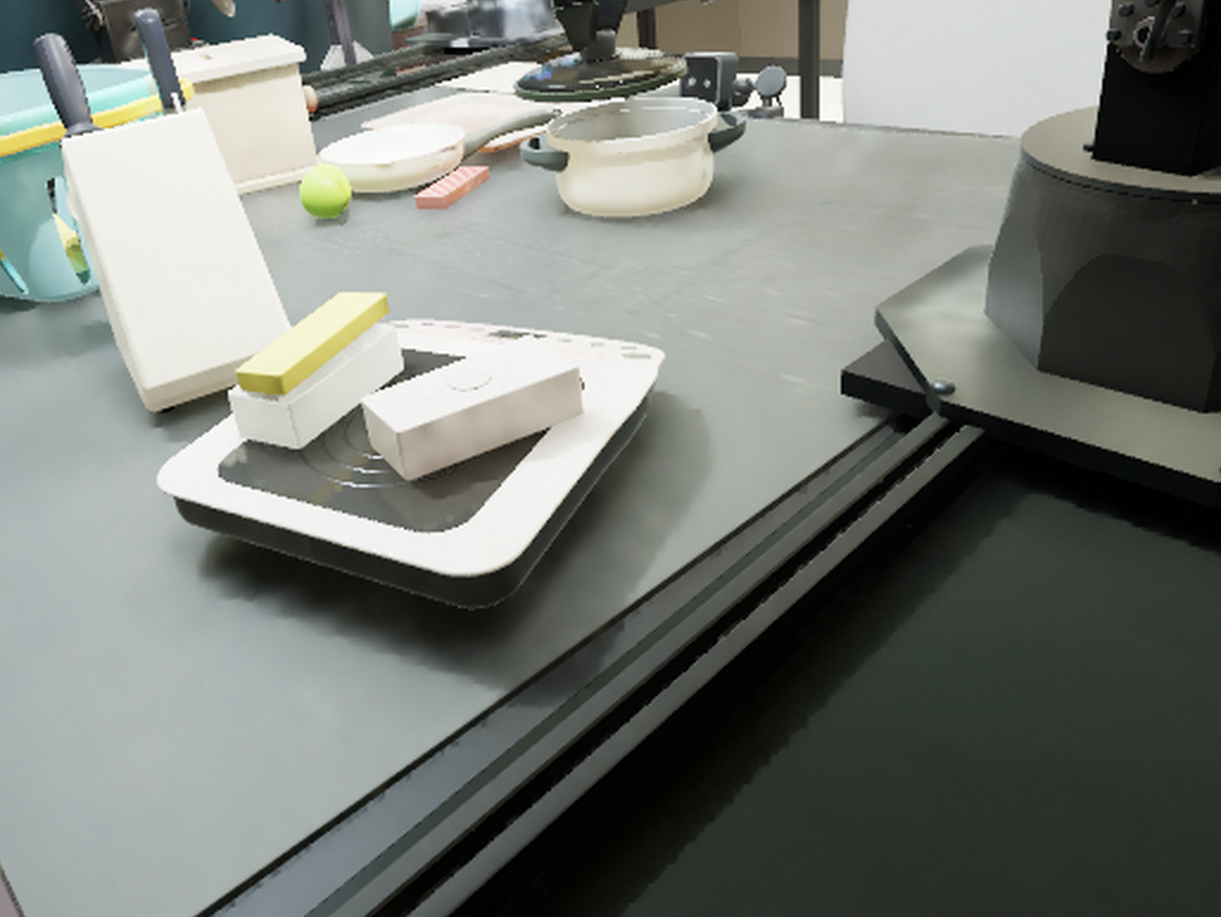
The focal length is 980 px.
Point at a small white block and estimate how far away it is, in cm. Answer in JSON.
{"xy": [300, 409], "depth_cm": 36.6}
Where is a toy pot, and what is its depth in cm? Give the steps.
Pixel: (654, 162)
Edge pixels: (523, 156), (712, 156)
Size in the image = 712 - 523 = 189 px
True size ≈ 12.7 cm
Depth = focal length · true size / size in the image = 980 · 12.7 / 189 = 65.9 cm
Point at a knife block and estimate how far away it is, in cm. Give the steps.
Pixel: (167, 319)
Edge pixels: (119, 126), (225, 389)
Size in the image = √((225 - 119)² + (389 - 126)²) = 284 px
True size ≈ 13.9 cm
Depth = focal length · true size / size in the image = 980 · 13.9 / 284 = 48.0 cm
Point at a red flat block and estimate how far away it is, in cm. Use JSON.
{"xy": [466, 174], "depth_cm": 77.1}
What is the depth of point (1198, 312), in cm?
31.3
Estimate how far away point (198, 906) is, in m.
0.24
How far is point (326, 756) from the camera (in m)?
0.28
